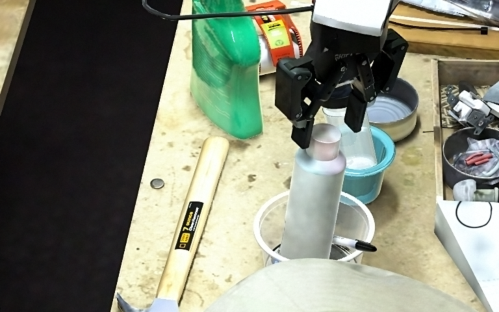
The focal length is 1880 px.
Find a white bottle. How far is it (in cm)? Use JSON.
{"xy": [313, 179], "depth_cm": 185.0}
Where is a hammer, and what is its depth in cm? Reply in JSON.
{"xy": [209, 169], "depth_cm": 204.3}
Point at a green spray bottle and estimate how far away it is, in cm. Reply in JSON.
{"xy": [230, 60], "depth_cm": 204.4}
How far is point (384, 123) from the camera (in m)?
2.080
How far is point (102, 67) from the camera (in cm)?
368.2
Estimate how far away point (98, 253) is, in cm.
329.4
